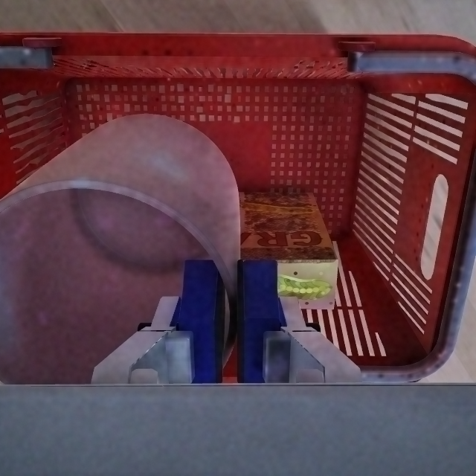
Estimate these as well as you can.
horizontal and vertical TCP correction for the red shopping basket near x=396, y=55 = Right: 0.071 m, then up: 0.057 m.
forward reach from the gripper tips to the red shopping basket = 0.099 m.
